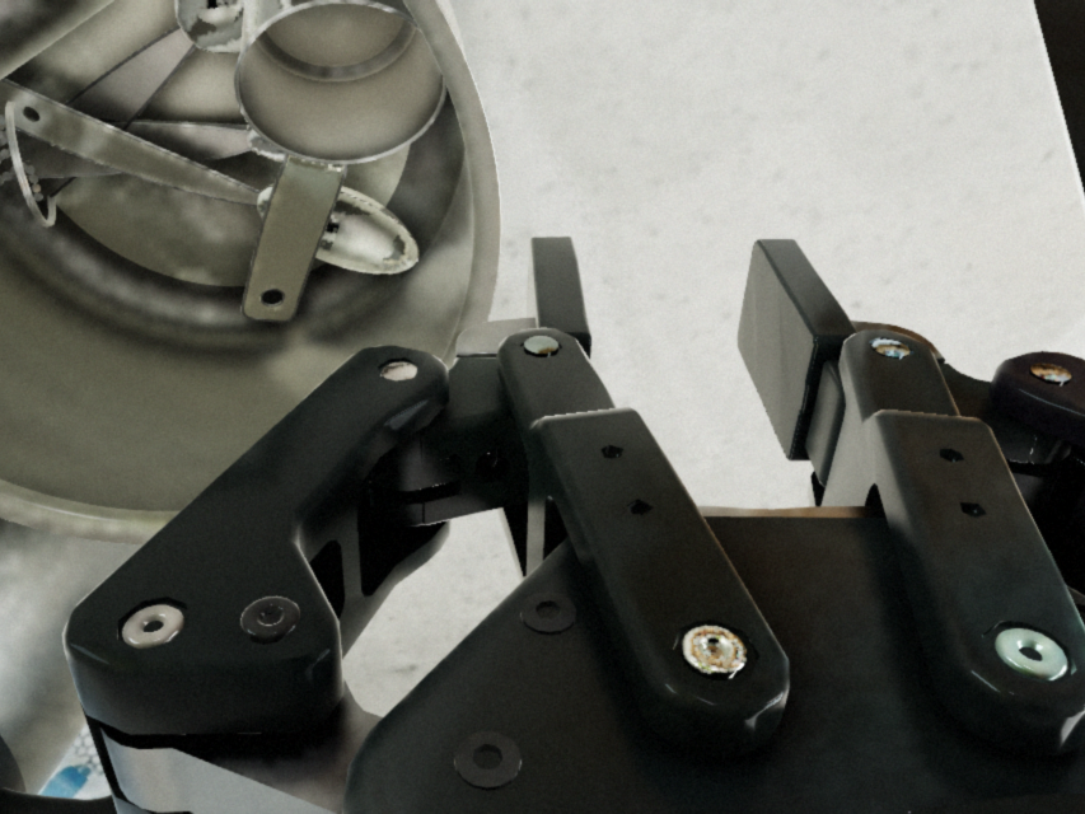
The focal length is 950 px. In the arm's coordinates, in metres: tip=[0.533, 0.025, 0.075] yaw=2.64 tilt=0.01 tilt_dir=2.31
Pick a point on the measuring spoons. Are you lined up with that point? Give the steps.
Measuring spoons: pixel (40, 146)
Going straight down, the gripper lands at: (581, 88)
Offset right in the image ≈ -0.163 m
Offset up in the image ≈ -0.016 m
Image right, in the arm's axes = (cos(yaw), sin(yaw)) = (cos(2.64), sin(2.64)) = (-0.877, 0.481)
Image up, in the arm's axes = (-sin(yaw), cos(yaw)) = (-0.481, -0.877)
Move = offset right × image right + offset up × image up = -0.163 × (-0.877, 0.481) + (-0.016) × (-0.481, -0.877) = (0.151, -0.064) m
Target = tip + move = (0.533, 0.025) + (0.151, -0.064) = (0.684, -0.039) m
Length of the move = √(0.151² + (-0.064)²) = 0.164 m
Lined up (within 0.02 m)? 0.164 ≥ 0.02, so no
